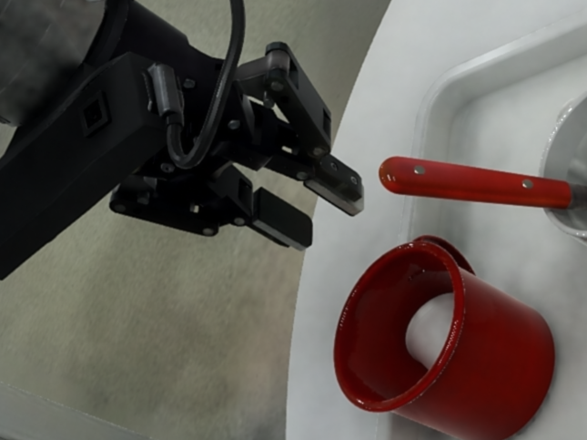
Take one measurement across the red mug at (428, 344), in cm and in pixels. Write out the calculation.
Real size ≈ 11.3 cm
Edges: (354, 286), (528, 422)
Size in the image = √((528 - 354)² + (422 - 286)²) = 221 px
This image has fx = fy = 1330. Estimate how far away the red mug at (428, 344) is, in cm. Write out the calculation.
Depth = focal length · real size / size in the image = 1330 · 11.3 / 221 = 68.0 cm
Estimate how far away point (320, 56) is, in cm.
247.0
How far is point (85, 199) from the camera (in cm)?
56.0
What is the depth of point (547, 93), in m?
0.780
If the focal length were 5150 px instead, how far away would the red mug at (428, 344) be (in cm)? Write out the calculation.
Depth = focal length · real size / size in the image = 5150 · 11.3 / 221 = 263.3 cm
